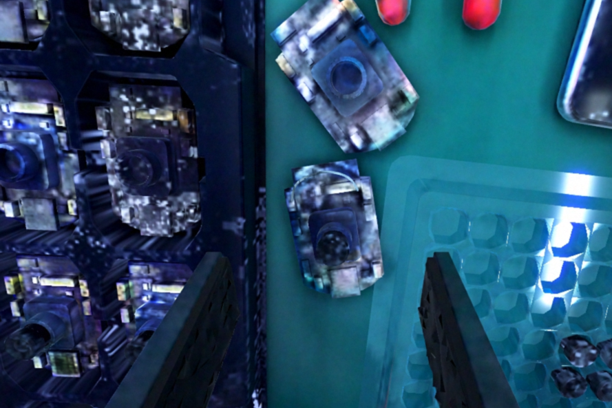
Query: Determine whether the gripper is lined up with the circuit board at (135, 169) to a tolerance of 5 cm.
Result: no
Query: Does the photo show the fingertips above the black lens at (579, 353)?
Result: yes
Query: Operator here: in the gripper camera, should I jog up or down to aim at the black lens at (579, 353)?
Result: down
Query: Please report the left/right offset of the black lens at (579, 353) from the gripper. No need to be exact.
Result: right: 12 cm
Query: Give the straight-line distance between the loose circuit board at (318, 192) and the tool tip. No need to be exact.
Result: approximately 7 cm
